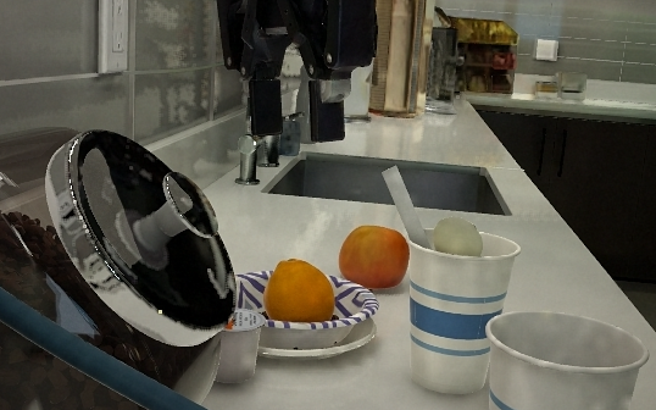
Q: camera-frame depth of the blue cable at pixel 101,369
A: Roughly 247 millimetres.
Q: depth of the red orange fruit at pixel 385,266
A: Roughly 844 millimetres.
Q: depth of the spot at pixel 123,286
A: Roughly 379 millimetres.
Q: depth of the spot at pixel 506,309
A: Roughly 831 millimetres.
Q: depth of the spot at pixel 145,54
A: Roughly 1047 millimetres.
